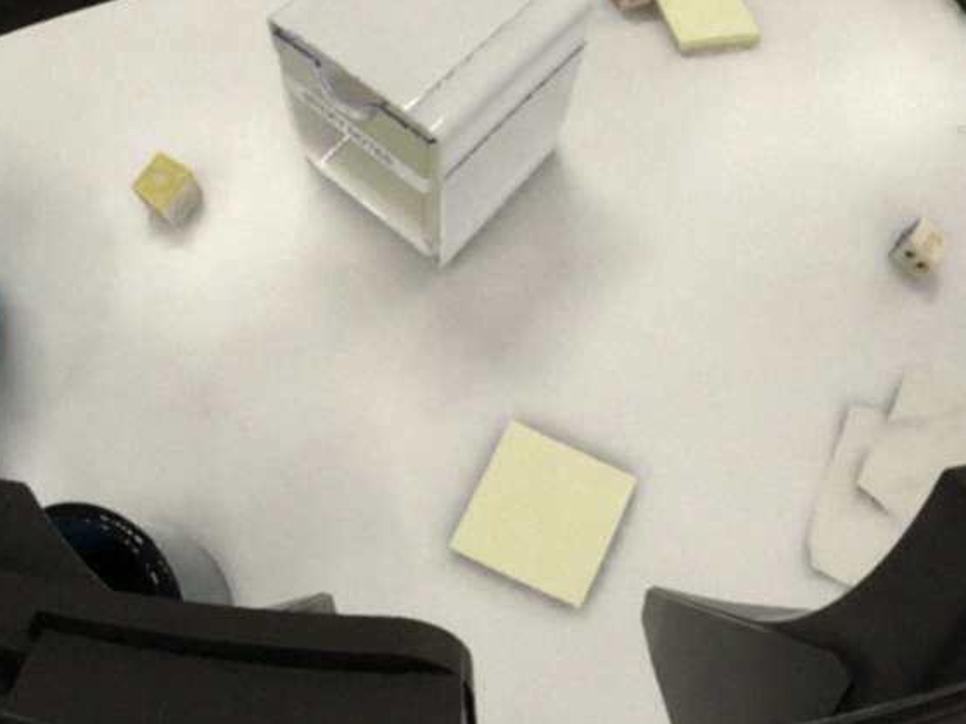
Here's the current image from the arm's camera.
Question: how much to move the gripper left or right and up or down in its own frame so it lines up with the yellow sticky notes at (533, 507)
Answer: right by 0.023 meters, down by 0.118 meters

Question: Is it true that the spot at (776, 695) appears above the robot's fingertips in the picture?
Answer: no

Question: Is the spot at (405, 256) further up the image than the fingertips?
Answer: yes

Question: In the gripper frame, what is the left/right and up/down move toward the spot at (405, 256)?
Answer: left by 0.047 meters, down by 0.019 meters

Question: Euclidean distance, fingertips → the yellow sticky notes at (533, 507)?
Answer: 0.208 meters

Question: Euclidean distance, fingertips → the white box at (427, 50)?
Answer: 0.236 meters

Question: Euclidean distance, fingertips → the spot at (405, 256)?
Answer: 0.284 meters

